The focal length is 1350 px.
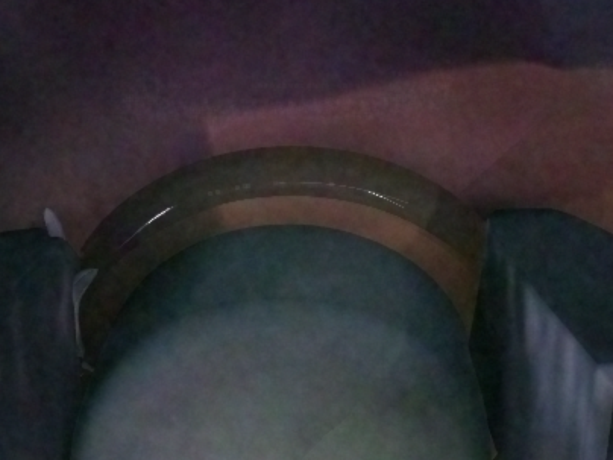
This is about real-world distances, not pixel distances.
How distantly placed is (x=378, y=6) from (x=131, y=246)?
0.023m

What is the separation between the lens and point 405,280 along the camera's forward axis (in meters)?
0.087

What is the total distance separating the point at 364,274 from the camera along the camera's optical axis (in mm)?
85

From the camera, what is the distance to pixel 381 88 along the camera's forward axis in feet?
0.287

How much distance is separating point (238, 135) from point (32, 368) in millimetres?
20

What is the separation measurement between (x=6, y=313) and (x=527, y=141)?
1.42 inches

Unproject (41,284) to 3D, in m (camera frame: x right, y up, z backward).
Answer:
(-0.016, -0.003, -0.083)

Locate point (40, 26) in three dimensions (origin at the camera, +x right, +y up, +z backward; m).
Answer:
(-0.017, 0.013, -0.086)

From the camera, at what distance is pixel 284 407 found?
3.26 inches

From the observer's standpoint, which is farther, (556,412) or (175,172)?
(175,172)

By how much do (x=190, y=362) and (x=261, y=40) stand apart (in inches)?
0.83

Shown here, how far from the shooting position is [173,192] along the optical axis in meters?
0.089

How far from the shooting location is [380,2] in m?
0.085

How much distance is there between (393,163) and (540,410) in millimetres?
23

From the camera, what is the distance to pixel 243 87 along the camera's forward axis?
0.088 m

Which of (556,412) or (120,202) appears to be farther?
(120,202)

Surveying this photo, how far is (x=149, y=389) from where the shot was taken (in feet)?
0.267

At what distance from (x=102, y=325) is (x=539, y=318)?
0.112ft

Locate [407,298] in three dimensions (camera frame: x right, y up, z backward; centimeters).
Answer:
(0.6, -0.4, -8.5)

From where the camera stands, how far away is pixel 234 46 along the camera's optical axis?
0.086 m
